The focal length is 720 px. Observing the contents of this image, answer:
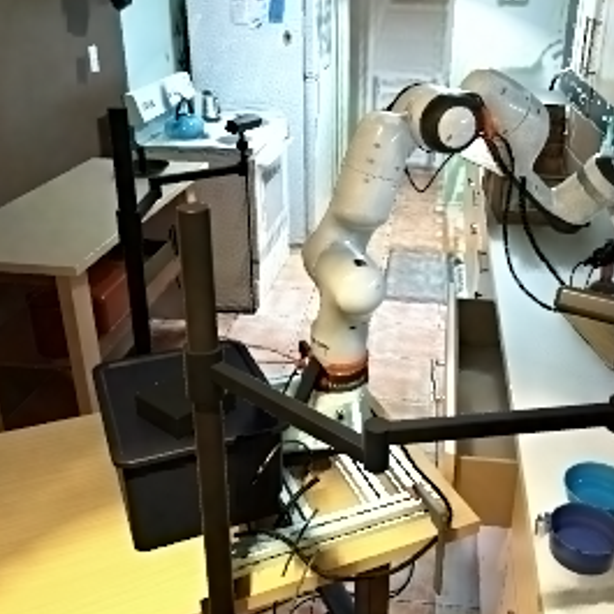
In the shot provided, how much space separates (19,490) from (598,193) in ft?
4.09

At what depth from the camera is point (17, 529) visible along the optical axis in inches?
51.83

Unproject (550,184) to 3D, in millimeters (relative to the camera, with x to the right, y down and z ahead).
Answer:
(805, -406, 2303)

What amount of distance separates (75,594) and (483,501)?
778 mm

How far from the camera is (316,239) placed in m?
1.34

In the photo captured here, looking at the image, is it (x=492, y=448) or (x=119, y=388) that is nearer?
(x=119, y=388)

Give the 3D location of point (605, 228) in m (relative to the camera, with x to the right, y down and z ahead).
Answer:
(1.010, -0.266, 2.345)

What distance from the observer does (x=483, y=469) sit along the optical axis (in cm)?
142.6

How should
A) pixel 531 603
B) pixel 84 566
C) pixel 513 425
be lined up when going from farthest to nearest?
pixel 84 566
pixel 531 603
pixel 513 425

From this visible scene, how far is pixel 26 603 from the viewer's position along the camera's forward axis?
1167mm

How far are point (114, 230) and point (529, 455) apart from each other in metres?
1.69

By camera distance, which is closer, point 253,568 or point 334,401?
point 253,568

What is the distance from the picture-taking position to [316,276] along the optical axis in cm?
131.5

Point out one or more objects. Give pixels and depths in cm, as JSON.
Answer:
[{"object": "dark blue container", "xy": [596, 531], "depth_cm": 109.6}]

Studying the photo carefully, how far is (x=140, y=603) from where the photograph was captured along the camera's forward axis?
3.800ft

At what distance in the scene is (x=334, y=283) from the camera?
4.079 feet

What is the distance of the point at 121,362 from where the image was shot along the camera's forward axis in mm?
1442

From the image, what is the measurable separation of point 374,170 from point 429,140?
0.354 feet
